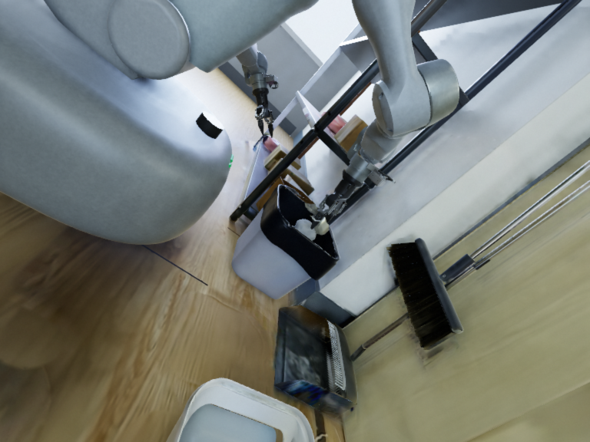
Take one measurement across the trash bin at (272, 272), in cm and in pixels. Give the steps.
Real size ~ 23.6 cm
Opposite edges: (243, 232), (286, 294)
Size in the image = sqrt((286 - 243)**2 + (294 - 232)**2) = 75 px
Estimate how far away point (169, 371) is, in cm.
53.1
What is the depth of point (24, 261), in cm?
48.7
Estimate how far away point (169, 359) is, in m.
0.547
